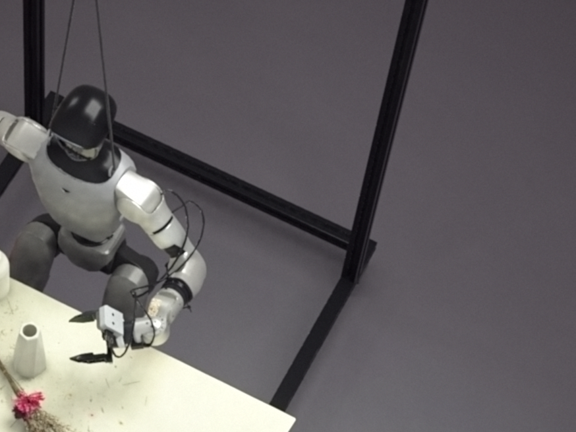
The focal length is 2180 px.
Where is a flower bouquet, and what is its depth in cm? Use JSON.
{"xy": [26, 402], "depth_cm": 450.3}
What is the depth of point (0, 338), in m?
4.636
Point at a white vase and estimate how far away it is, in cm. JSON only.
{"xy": [26, 351], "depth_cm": 451.3}
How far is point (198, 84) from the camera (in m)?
5.957
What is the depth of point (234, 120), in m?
5.908
